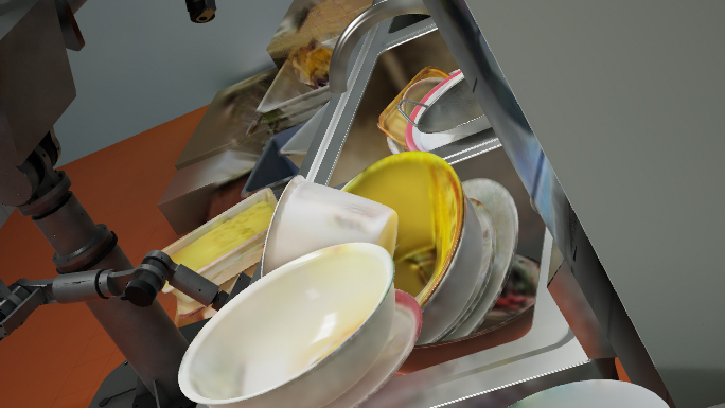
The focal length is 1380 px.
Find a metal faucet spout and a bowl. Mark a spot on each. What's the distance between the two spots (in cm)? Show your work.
Metal faucet spout: pixel (399, 4), depth ≈ 161.7 cm
Bowl: pixel (345, 307), depth ≈ 176.3 cm
Gap in the image plane ≈ 37.1 cm
Depth gap = 176.3 − 161.7 = 14.6 cm
Distance = √(gap in the image plane² + depth gap²) = √(37.1² + 14.6²) = 39.9 cm
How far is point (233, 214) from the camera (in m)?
4.067
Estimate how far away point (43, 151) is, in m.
2.820
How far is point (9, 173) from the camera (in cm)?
275.9
